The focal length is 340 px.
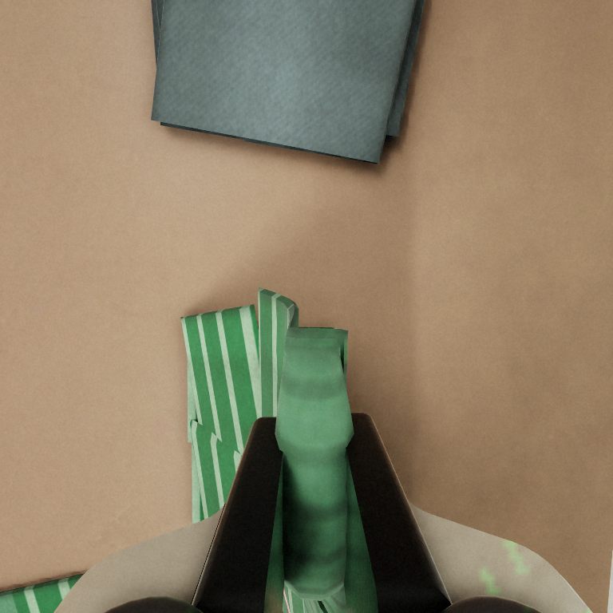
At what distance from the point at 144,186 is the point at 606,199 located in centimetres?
28.6

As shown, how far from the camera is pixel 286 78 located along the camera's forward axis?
0.618 feet

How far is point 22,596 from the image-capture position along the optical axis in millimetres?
244

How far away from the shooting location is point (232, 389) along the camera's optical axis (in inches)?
6.80

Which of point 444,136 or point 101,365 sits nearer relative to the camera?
point 444,136

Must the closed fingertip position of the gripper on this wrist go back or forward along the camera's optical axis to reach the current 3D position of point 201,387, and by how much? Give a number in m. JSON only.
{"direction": "forward", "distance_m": 0.140}

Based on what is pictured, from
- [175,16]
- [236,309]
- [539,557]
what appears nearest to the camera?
[539,557]

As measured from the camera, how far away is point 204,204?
21.6cm

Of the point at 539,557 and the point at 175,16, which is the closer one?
the point at 539,557

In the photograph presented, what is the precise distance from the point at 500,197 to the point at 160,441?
0.895ft

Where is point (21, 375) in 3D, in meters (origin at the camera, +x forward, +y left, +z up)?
(0.232, 0.193, -0.047)

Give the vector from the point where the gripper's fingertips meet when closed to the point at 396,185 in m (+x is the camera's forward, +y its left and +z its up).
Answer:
(0.146, -0.054, 0.105)

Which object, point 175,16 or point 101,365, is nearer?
point 175,16

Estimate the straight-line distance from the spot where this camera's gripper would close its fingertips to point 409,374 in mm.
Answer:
173

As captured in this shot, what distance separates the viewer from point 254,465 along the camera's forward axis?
47 millimetres

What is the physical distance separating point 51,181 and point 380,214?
0.686 ft

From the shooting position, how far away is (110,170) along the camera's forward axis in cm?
21.5

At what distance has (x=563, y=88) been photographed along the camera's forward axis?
20.3 centimetres

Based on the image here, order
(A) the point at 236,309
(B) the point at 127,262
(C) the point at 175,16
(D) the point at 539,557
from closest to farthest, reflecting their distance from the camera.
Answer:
(D) the point at 539,557 < (A) the point at 236,309 < (C) the point at 175,16 < (B) the point at 127,262

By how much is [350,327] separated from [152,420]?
0.488 feet

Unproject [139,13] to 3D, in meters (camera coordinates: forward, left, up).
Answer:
(0.204, 0.100, 0.176)

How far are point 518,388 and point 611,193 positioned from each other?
0.132 m

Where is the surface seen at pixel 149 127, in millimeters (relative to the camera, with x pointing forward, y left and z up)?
(211, 97, 111)

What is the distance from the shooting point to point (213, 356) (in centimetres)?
18.5

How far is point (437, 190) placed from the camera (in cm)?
21.1

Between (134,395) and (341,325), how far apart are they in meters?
0.147

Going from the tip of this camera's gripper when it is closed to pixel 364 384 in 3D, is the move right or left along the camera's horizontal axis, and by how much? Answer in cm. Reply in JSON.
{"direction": "right", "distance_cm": 3.7}
